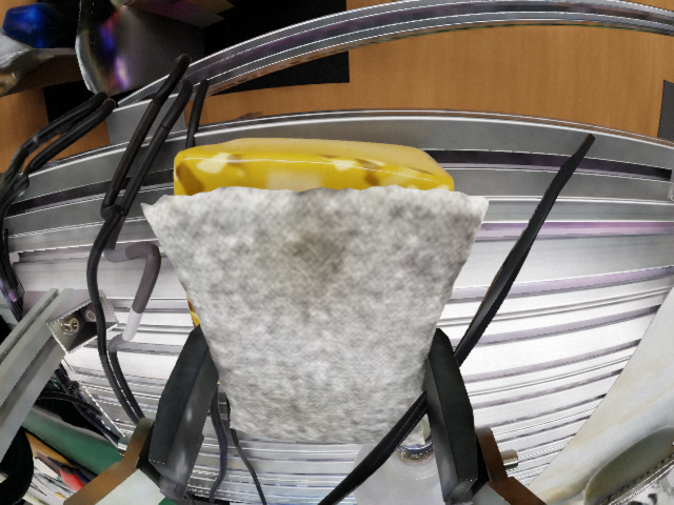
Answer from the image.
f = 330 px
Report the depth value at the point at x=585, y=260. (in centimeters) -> 16.8 centimeters
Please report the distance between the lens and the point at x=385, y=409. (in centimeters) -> 10.9 centimeters
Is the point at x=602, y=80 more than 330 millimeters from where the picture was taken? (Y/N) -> Y
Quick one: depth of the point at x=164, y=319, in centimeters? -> 19.0 centimeters
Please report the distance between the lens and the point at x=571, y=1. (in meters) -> 0.130 meters
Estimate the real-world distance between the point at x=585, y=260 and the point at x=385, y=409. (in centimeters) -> 15.8 centimeters
